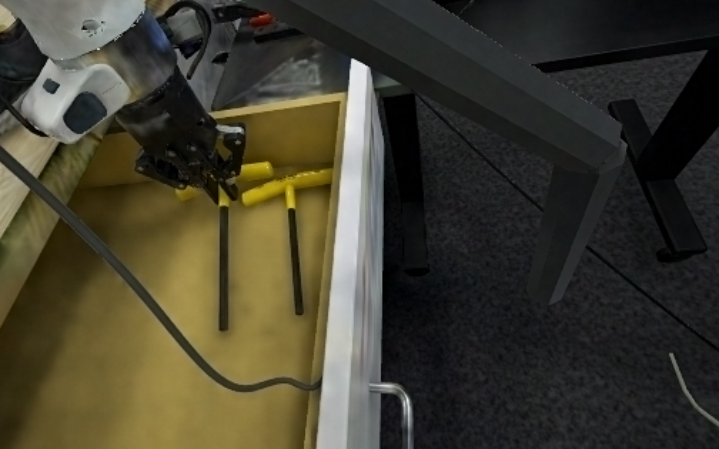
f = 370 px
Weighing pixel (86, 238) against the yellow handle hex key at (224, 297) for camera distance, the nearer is pixel (86, 238).
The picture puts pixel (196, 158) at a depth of 39.4 cm.
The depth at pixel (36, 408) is 39.4 cm.
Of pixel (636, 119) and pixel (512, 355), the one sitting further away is pixel (636, 119).
